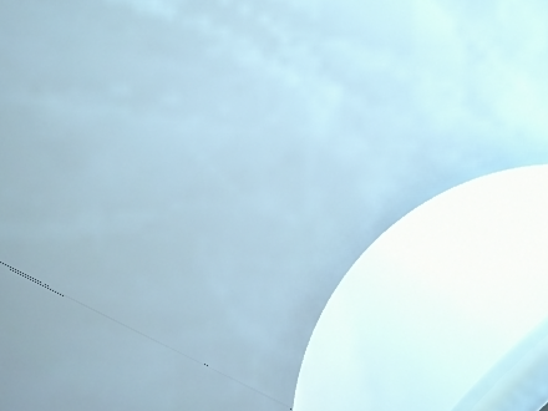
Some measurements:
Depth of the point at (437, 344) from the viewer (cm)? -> It's roughly 7.4 centimetres from the lens.
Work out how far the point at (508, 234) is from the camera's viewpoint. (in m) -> Looks like 0.088 metres.
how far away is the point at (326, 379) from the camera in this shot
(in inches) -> 4.3 inches from the camera.
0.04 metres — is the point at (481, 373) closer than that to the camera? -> No
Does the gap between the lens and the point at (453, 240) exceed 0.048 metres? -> Yes
